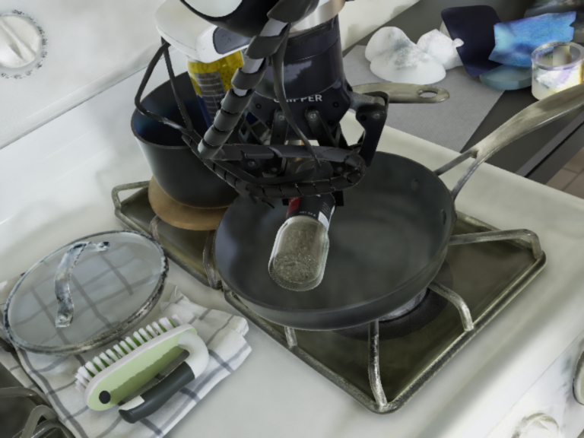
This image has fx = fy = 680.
Can you estimate how far the blue cloth near (517, 42) is from the scrubbing brush near (144, 364) (inches)? Roughly is fine. Use a full sentence.
A straight line from the scrubbing brush near (144, 364) to the blue cloth near (517, 42) would be 36 inches long.
Looking at this photo, would you say the stove grate near (501, 303) is nearer to the camera than the glass pot lid near (114, 271)?
yes
Depth reading at the blue cloth near (517, 42) (inches)? Roughly is fine. Use a full sentence.
The depth at the blue cloth near (517, 42) is 47 inches.
Figure out whether the dark navy slab near (458, 26) or the scrubbing brush near (144, 364) is nearer the camera. Use a full sentence.
Between the scrubbing brush near (144, 364) and the dark navy slab near (458, 26), the one closer to the camera is the scrubbing brush.
The small jar near (289, 255) and the surface at (490, 34): which of them is farther from the lens? Use a full sentence.
Comparing the small jar near (289, 255) with the surface at (490, 34), the object at greater depth is the surface at (490, 34).
